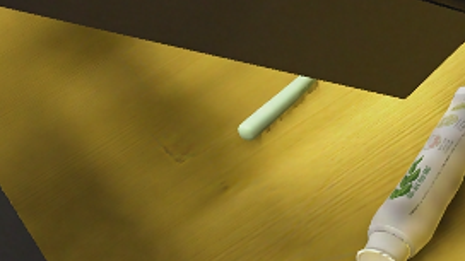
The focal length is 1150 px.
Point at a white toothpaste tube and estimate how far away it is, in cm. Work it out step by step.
Location: (426, 208)
Edges: (424, 146), (464, 172)
Apparent span = sqrt((464 - 424)^2 + (172 - 146)^2) = 48 px
Actual span ≈ 3.1 cm
Distance = focal length * actual span / apparent span = 1150 * 3.1 / 48 = 74.3 cm
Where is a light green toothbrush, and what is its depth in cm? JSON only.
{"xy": [269, 115], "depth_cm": 84.3}
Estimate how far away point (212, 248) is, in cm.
77.2
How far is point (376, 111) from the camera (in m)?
0.819
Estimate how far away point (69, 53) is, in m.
1.044
